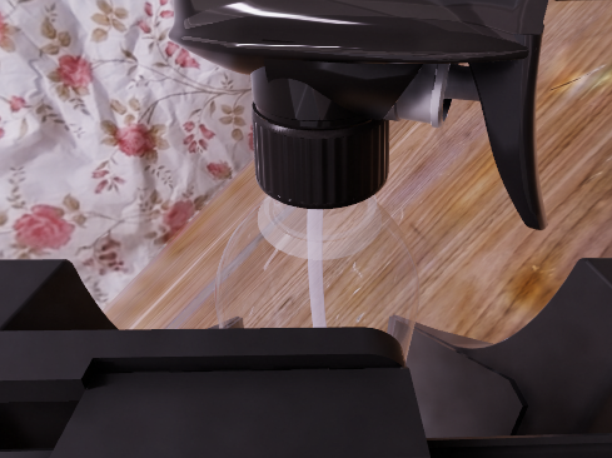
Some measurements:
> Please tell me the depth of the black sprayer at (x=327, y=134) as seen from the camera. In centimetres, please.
I'd say 7 centimetres.
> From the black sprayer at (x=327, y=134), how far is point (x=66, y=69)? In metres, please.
Approximately 0.65 metres.
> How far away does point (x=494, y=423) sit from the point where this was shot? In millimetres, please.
It's roughly 77 millimetres from the lens.
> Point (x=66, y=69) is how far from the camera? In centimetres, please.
Roughly 56 centimetres.
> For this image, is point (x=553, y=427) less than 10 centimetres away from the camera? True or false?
true
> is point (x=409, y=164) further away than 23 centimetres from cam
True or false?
true
